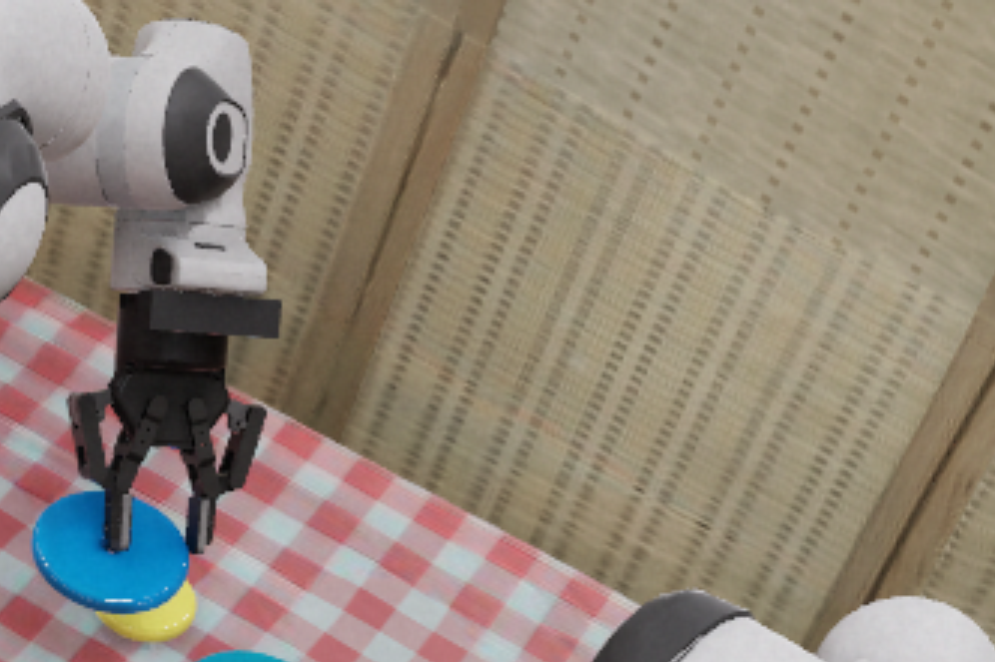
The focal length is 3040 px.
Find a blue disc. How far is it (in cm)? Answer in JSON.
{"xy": [88, 558], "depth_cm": 203.0}
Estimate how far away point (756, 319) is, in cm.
242.8
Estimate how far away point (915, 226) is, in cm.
230.7
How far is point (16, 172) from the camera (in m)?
1.537
